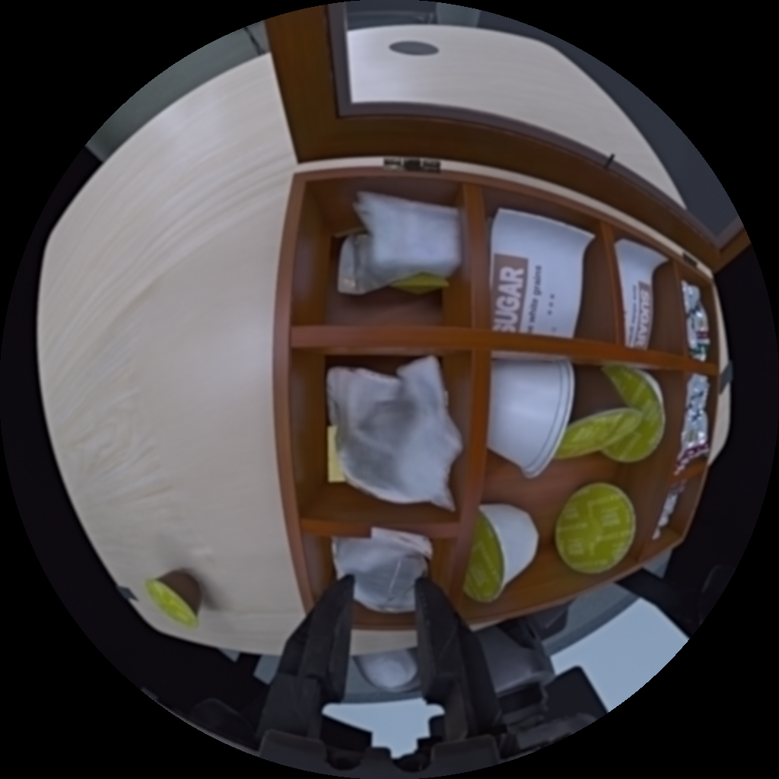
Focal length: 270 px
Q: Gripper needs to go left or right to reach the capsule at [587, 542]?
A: Right.
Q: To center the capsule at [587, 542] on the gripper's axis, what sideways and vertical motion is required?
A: Right 11.5 centimetres, down 1.3 centimetres.
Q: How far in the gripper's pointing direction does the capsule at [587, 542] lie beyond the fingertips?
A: 1.5 centimetres.
